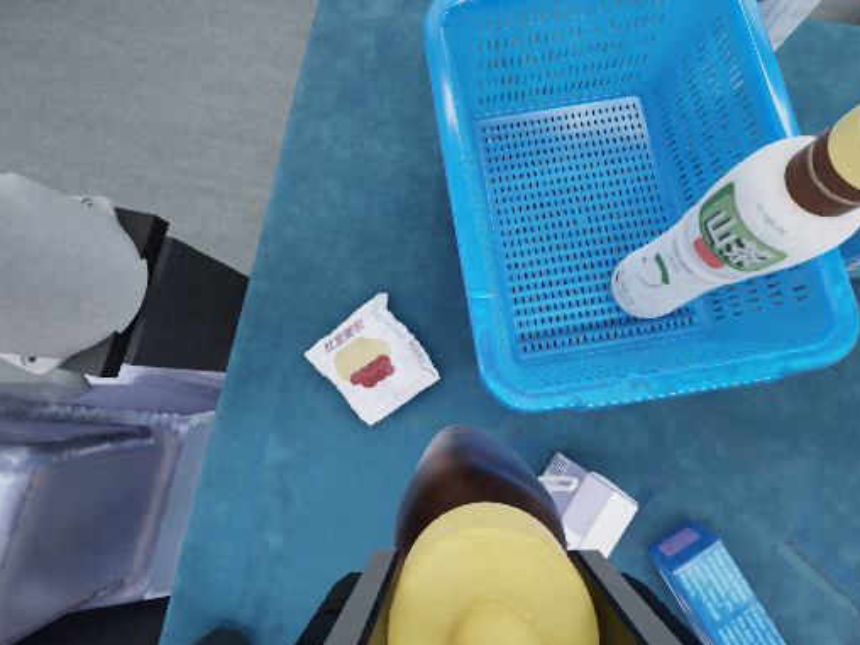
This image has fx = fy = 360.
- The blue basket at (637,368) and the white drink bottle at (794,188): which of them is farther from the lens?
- The blue basket.
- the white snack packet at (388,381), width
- 8.3 centimetres.
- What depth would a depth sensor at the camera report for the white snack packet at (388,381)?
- 33.3 centimetres.
